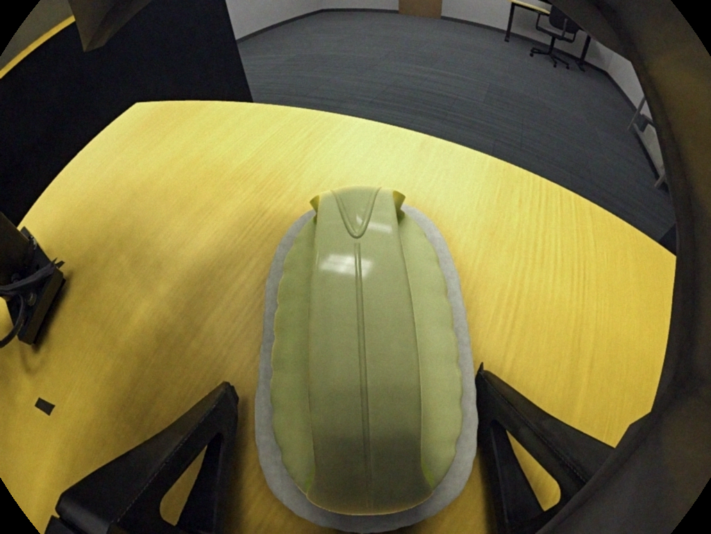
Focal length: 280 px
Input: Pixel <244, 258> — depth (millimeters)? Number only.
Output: 144
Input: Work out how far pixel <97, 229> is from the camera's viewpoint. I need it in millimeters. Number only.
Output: 171
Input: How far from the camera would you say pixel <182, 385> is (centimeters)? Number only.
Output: 10.9
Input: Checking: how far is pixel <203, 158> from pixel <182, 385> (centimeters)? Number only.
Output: 17.5
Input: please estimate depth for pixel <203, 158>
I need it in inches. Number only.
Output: 7.8
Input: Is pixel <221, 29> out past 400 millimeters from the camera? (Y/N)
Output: Y
